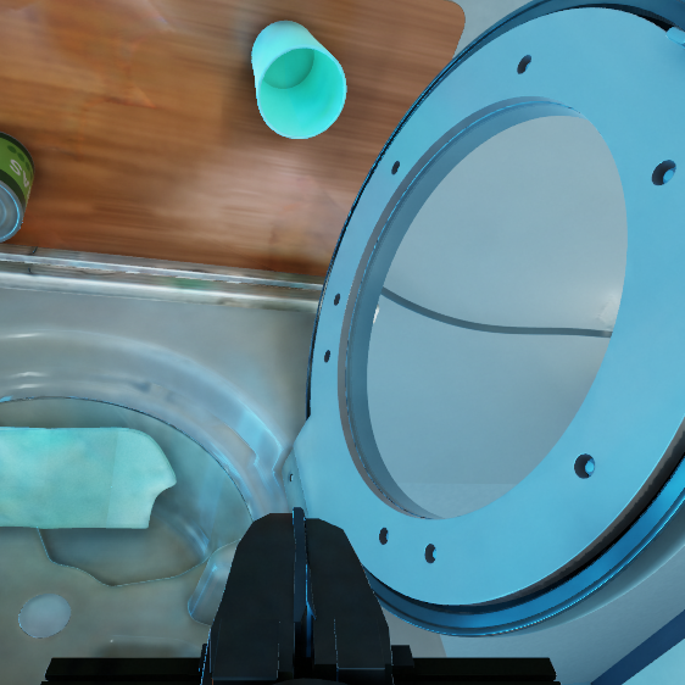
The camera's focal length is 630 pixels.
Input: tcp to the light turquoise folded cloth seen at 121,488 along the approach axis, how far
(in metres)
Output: Approx. 0.226 metres.
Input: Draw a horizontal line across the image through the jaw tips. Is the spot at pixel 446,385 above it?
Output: Yes.
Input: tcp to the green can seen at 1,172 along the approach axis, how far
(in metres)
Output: Approx. 0.245 metres.
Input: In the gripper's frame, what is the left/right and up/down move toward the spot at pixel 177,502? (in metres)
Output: 0.088 metres to the left, 0.160 metres down.
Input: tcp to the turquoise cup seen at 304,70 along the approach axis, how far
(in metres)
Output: Approx. 0.306 metres.
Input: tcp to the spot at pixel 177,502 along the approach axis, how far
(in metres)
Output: Approx. 0.254 metres.
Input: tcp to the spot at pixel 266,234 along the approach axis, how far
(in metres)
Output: Approx. 0.345 metres.
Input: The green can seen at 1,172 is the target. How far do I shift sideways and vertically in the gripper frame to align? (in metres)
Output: 0.169 metres to the left, 0.069 metres up.
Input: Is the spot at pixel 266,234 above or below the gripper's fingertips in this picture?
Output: Above.
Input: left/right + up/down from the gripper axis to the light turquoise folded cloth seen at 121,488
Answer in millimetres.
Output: 118 millimetres to the left, 130 millimetres down.
